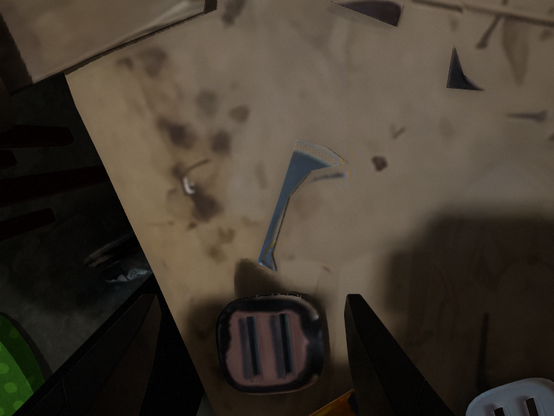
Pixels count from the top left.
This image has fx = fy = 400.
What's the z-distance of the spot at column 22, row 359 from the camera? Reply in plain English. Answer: Roughly 77.5 cm from the viewpoint.
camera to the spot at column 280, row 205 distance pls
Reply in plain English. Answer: 16.4 cm or so.
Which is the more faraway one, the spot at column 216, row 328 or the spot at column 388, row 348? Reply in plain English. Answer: The spot at column 216, row 328 is further away.
